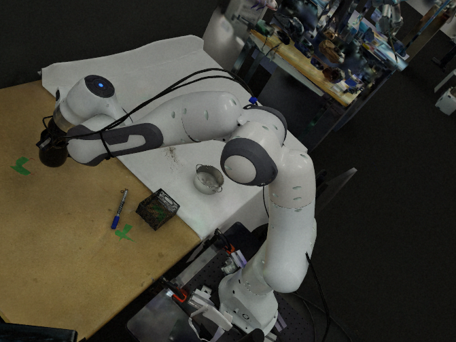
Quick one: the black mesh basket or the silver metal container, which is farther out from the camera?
The silver metal container.
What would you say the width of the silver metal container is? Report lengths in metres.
About 0.13m.
